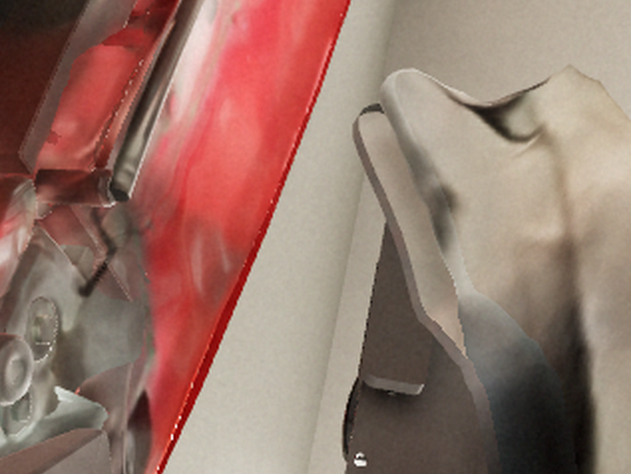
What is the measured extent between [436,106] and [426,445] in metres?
0.187

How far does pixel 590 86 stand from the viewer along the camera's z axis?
112mm

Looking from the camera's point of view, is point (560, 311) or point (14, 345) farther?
point (14, 345)

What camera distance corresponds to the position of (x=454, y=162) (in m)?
0.116

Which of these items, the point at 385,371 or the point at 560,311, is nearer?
the point at 560,311

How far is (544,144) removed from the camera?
0.356ft

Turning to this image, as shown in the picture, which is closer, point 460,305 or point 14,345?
point 460,305

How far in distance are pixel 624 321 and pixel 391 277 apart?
0.198 metres

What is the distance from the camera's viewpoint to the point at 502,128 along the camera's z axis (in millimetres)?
119

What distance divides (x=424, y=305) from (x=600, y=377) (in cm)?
4.1

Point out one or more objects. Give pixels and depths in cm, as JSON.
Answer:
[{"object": "rubber hood stopper", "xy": [12, 361], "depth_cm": 27.8}]

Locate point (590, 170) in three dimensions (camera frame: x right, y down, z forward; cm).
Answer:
(3.0, -0.7, 10.1)

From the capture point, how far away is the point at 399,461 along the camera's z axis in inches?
11.30

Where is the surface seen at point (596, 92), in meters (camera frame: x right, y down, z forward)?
(0.034, -0.017, 0.111)

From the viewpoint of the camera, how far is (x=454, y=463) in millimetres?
287

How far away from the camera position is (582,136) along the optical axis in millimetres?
105

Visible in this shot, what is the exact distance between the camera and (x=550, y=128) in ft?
0.362
